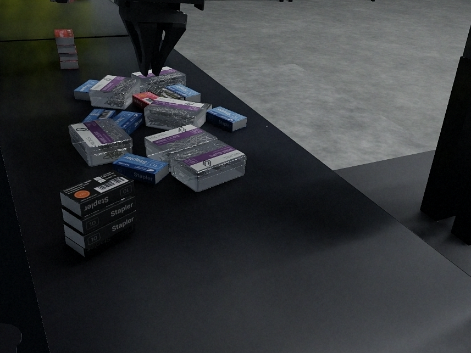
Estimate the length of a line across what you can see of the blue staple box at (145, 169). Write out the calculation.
Real size ≈ 5.6 cm
Endpoints: (113, 162), (167, 175)
Size in the image = √((167 − 113)² + (175 − 162)²) = 56 px
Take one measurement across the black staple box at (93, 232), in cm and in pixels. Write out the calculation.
Real size ≈ 5.0 cm
Endpoints: (67, 237), (130, 225)
Size in the image = √((130 − 67)² + (237 − 225)²) = 64 px
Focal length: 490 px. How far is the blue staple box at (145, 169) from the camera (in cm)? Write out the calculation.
Distance = focal length × real size / size in the image = 490 × 5.6 / 56 = 49.0 cm
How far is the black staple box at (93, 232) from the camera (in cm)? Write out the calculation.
Distance = focal length × real size / size in the image = 490 × 5.0 / 64 = 38.3 cm
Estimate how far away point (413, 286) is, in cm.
40.1
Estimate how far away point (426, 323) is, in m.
0.366
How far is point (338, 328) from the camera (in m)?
0.354
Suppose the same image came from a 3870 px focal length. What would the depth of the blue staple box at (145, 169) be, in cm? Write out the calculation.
Distance = focal length × real size / size in the image = 3870 × 5.6 / 56 = 387.0 cm
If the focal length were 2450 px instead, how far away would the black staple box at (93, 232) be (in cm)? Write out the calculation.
Distance = focal length × real size / size in the image = 2450 × 5.0 / 64 = 191.4 cm
